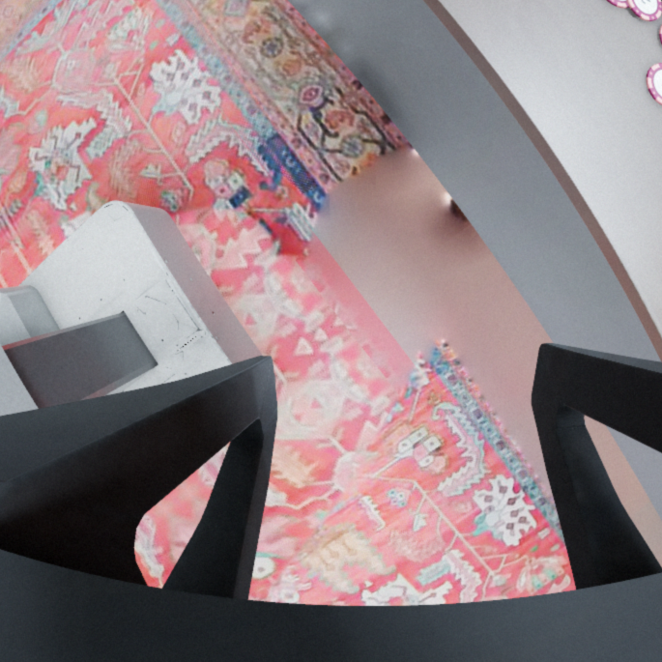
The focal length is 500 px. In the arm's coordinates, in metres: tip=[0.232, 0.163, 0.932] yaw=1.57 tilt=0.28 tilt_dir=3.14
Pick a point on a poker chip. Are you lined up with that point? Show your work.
Poker chip: at (660, 76)
Where the gripper would land: (375, 261)
Gap right in the picture ≈ 0.235 m
Gap up in the picture ≈ 0.177 m
Picture right, in the arm's axes = (cos(yaw), sin(yaw)) = (cos(1.57), sin(1.57)) = (0.001, 1.000)
Picture up, in the arm's axes = (-sin(yaw), cos(yaw)) = (-1.000, 0.001)
Move = gap right × picture right + gap up × picture up = 0.235 × (0.001, 1.000) + 0.177 × (-1.000, 0.001) = (-0.177, 0.235) m
Goal = tip + move = (0.232, 0.163) + (-0.177, 0.235) = (0.055, 0.398) m
Distance to move = √((-0.177)² + 0.235²) = 0.294 m
Lined up (within 0.02 m)? 0.294 ≥ 0.02, so no
